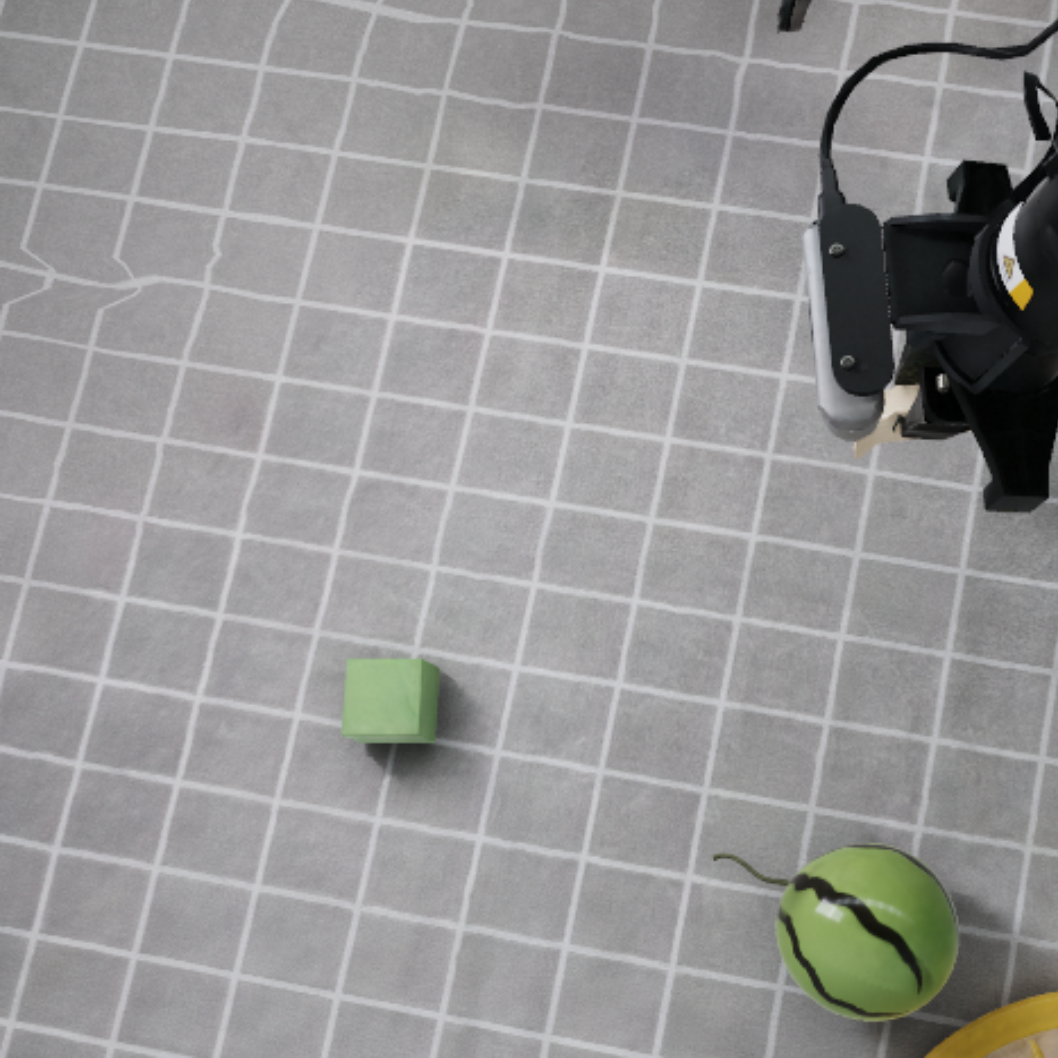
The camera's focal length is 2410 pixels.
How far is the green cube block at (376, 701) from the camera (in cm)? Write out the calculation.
Actual span ≈ 4.3 cm
Endpoints: (344, 701), (437, 701)
Span in the image = 437 − 344 = 93 px
Depth = focal length × actual span ÷ span in the image = 2410 × 4.3 ÷ 93 = 111.4 cm
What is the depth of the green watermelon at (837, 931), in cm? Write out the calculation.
Actual span ≈ 6.7 cm
Endpoints: (831, 849), (845, 1016)
Span in the image = √((845 − 831)² + (1016 − 849)²) = 168 px
Depth = focal length × actual span ÷ span in the image = 2410 × 6.7 ÷ 168 = 96.1 cm
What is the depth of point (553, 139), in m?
1.17
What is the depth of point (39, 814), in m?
1.09
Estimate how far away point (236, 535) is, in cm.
112.2
